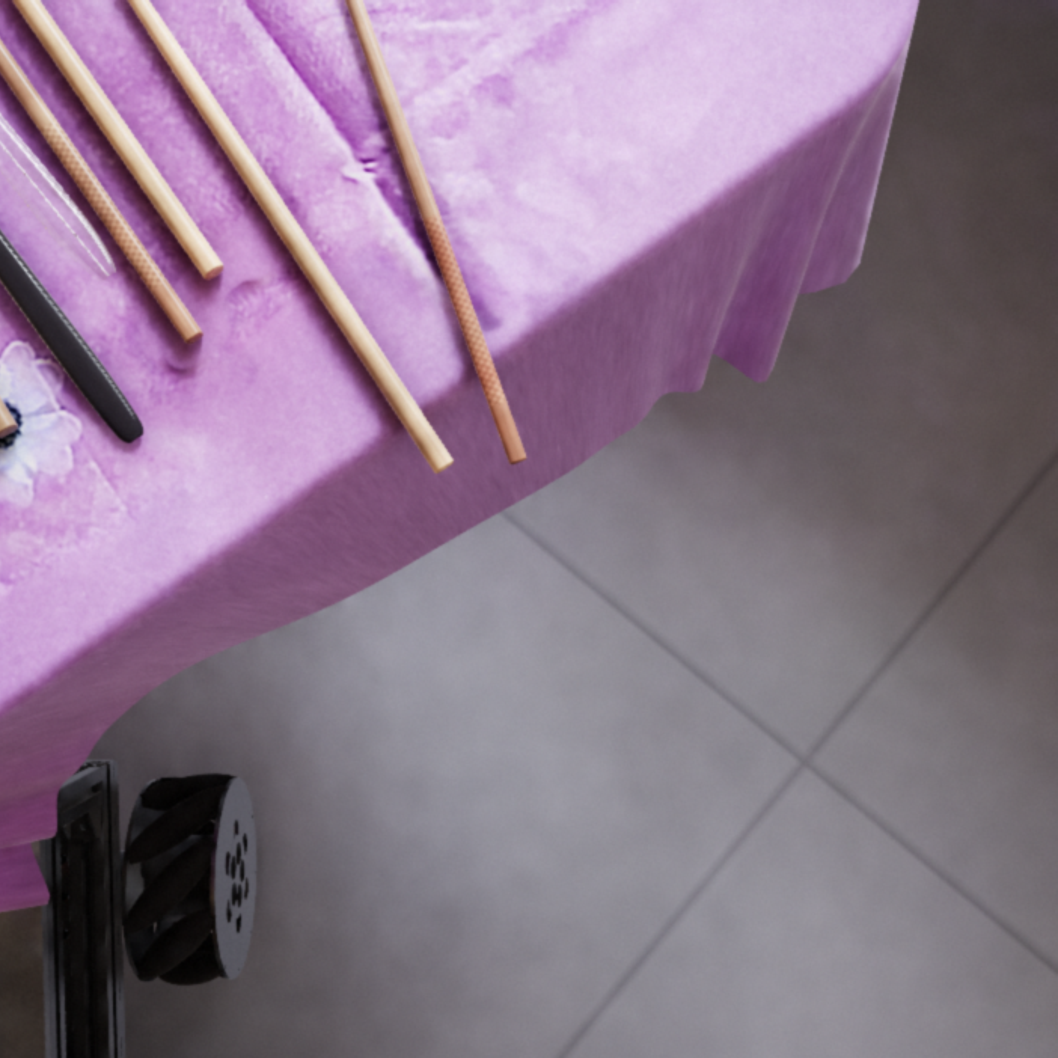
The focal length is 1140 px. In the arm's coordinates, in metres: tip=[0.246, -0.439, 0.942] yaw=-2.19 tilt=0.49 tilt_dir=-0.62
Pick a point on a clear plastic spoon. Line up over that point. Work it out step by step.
Clear plastic spoon: at (5, 145)
Spot straight below the gripper: (464, 627)
Offset right in the picture: about -0.144 m
Offset up in the picture: about 0.193 m
Picture right, in the arm's axes = (cos(yaw), sin(yaw)) = (cos(-2.19), sin(-2.19)) = (-0.580, -0.814)
Picture up, in the arm's axes = (-sin(yaw), cos(yaw)) = (0.814, -0.580)
Move = offset right * picture right + offset up * picture up = -0.144 * (-0.580, -0.814) + 0.193 * (0.814, -0.580) = (0.241, 0.005) m
New position = tip + move = (0.246, -0.439) + (0.241, 0.005) = (0.487, -0.434) m
Distance to move = sqrt(0.241^2 + 0.005^2) = 0.241 m
Lined up already (within 0.02 m)? 0.241 >= 0.02, so no
